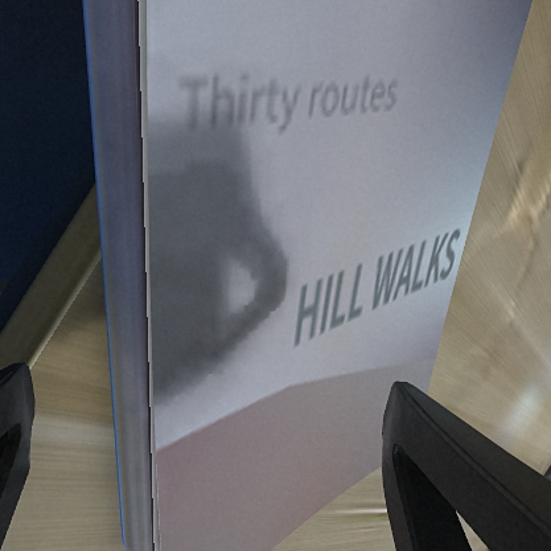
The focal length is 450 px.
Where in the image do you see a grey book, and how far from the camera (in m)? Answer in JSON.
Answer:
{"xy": [344, 205], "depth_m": 0.135}

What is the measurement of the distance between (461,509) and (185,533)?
101 millimetres

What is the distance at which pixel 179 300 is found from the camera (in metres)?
0.105

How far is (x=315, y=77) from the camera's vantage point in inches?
4.14

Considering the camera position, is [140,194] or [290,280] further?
[290,280]

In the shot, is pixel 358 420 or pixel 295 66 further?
pixel 358 420

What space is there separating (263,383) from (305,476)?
6.6cm

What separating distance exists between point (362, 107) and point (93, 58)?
7.0cm

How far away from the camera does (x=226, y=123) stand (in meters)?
0.093

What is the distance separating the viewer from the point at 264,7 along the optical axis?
87 millimetres

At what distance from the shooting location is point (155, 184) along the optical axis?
0.087 meters

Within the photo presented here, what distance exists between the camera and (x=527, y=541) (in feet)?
0.201

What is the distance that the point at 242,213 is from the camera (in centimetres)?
10.8

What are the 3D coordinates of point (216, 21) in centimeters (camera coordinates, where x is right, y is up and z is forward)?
(-1.1, 4.8, 8.0)

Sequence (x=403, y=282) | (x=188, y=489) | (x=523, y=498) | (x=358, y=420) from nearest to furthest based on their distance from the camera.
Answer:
(x=523, y=498) < (x=188, y=489) < (x=403, y=282) < (x=358, y=420)

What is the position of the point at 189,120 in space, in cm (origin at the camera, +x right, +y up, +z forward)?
(-1.7, 3.1, 8.6)

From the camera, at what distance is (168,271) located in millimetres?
99

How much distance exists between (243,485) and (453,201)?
0.127 meters
